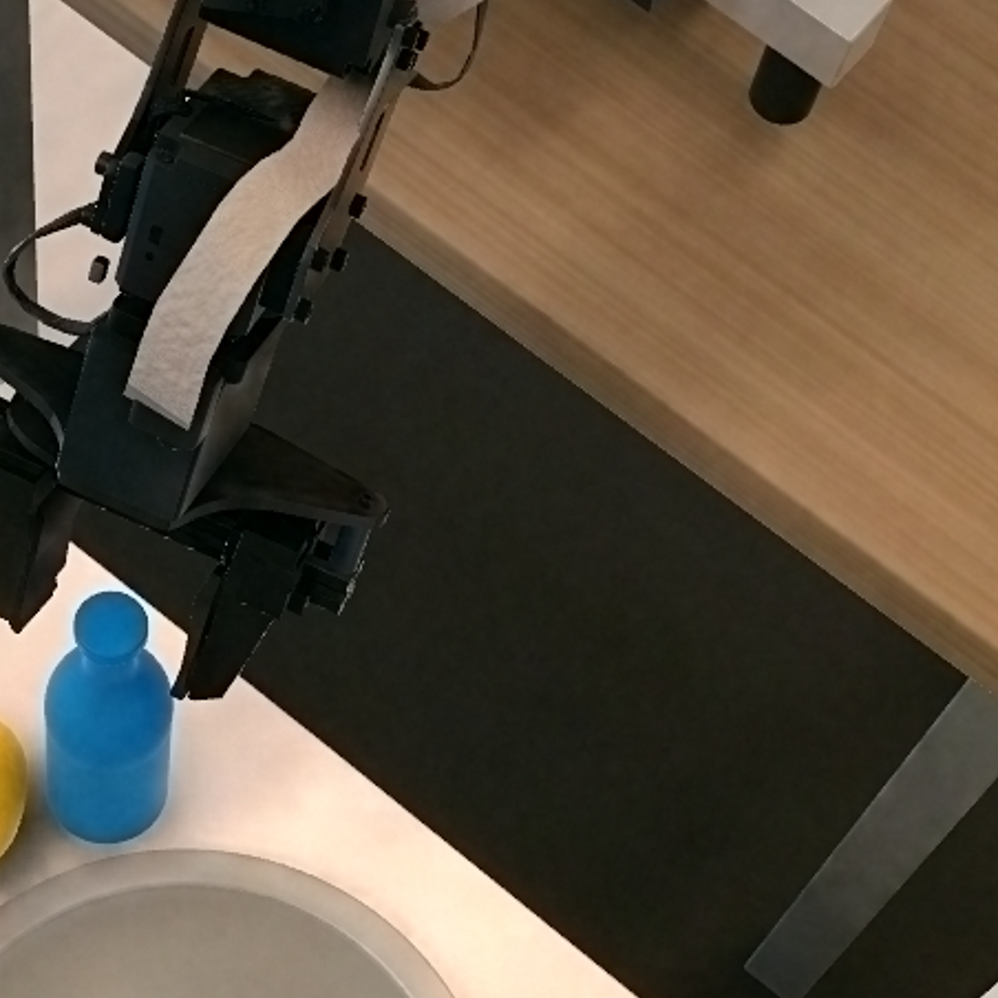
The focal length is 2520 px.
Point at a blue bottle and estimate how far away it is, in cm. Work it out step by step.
Position in the image: (118, 787)
Edge pixels: (44, 717), (171, 717)
Size in the image = 171 - 44 = 127 px
Real size ≈ 3.1 cm
Depth = focal length × real size / size in the image = 2520 × 3.1 / 127 = 61.5 cm
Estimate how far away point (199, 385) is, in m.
0.475
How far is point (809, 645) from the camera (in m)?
1.269
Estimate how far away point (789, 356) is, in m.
0.651
